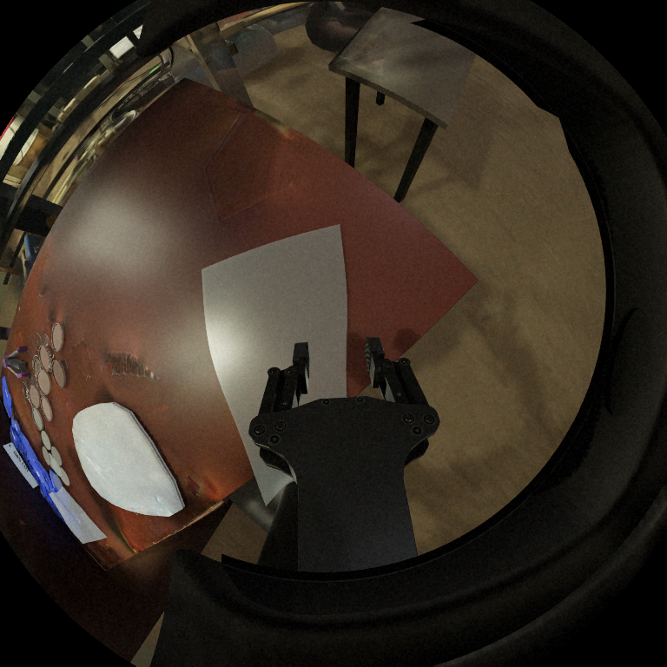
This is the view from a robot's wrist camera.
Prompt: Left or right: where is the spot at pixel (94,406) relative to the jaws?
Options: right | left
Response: left

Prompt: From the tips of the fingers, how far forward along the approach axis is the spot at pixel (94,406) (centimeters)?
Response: 0.5 cm

